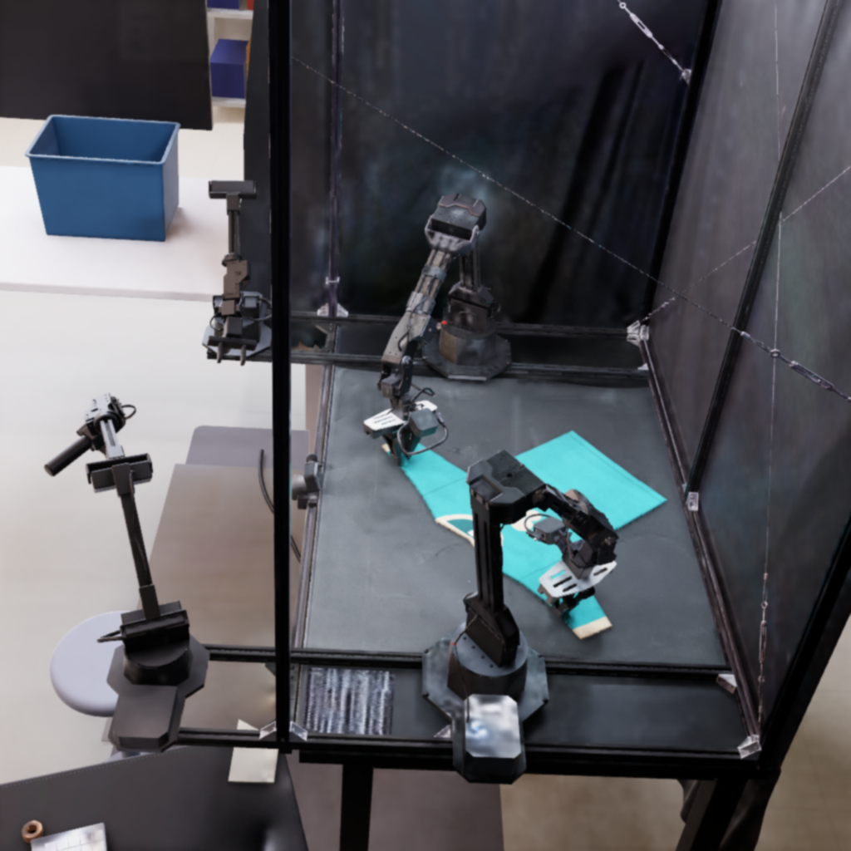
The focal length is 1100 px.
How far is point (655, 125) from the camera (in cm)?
234.9
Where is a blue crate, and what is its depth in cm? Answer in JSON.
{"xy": [96, 179], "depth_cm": 282.3}
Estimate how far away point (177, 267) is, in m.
2.857
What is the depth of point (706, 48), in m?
2.198
